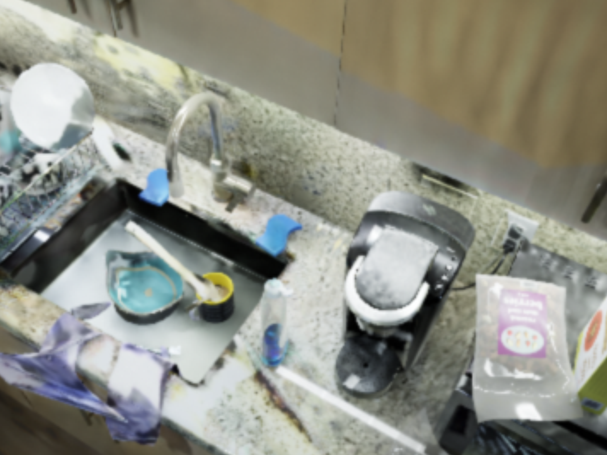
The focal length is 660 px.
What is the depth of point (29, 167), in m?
1.47
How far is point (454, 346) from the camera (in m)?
1.38
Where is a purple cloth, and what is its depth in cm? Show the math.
Location: (145, 380)
Edge pixels: (124, 441), (155, 354)
Apparent size = √((155 - 124)² + (441 - 354)²) = 92 px
Real size ≈ 18.2 cm
Depth = focal length · real size / apparent size = 660 · 18.2 / 92 = 130.6 cm
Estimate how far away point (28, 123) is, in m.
1.55
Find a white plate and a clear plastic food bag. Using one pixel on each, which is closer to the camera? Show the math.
White plate: at (60, 104), depth ≈ 154.4 cm
Clear plastic food bag: at (527, 331), depth ≈ 100.8 cm
Compare the depths: 100.8 < 154.4
Closer: clear plastic food bag
